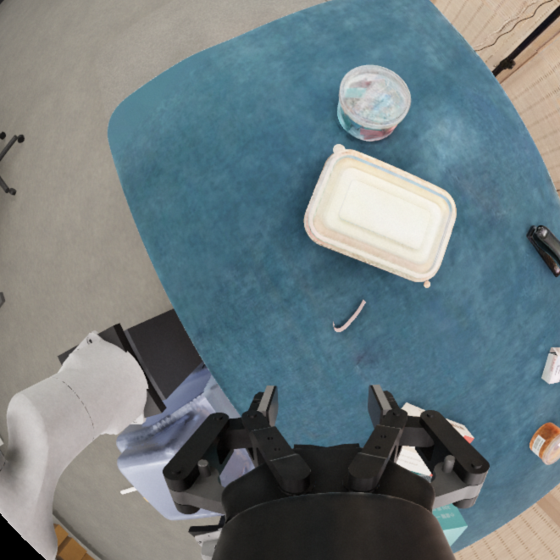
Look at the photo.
Operator: what sideways move puts the gripper in line with pixel (123, 342)?
Robot: left by 12.9 inches
Operator: Along the approach direction, how far must the gripper still advance to reach pixel (123, 342)?
Robot: approx. 8.2 inches
Operator: What direction, left or right, puts the gripper in line with pixel (110, 363)?
Robot: left
Operator: Compute the distance from the fingertips to pixel (147, 338).
Robot: approx. 16.5 inches
